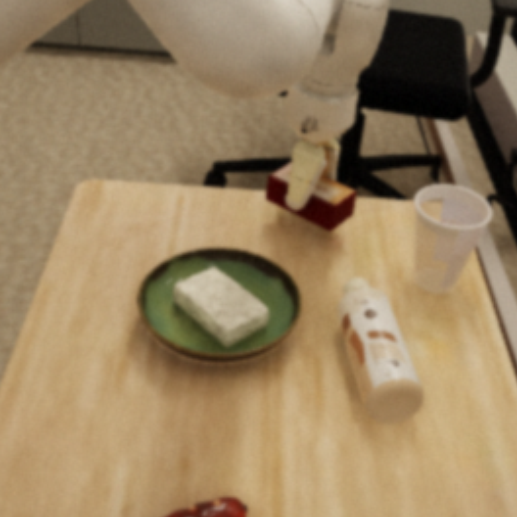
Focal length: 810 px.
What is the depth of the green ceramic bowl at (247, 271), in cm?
98.8
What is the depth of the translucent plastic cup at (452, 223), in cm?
110.9
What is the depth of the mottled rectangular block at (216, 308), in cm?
104.1
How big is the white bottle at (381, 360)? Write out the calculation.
True span ≈ 17.5 cm
Edges: (357, 287), (401, 420)
Span in pixels = √((401 − 357)² + (420 − 287)²) = 140 px
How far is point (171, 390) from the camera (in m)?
0.923
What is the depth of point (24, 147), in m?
2.161
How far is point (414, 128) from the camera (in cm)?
248.6
